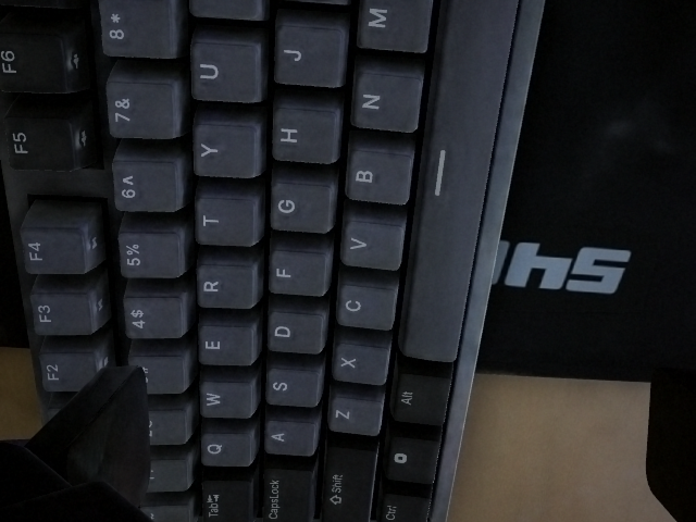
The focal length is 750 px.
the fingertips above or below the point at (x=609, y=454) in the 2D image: above
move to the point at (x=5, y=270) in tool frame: left by 11.7 cm, up by 0.8 cm and forward by 9.7 cm
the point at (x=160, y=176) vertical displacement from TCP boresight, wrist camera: up by 4.0 cm
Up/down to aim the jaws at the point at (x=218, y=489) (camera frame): down
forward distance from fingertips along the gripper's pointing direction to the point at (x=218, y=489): 8.4 cm
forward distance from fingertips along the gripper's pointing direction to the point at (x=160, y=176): 4.7 cm
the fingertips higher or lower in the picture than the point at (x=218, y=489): higher
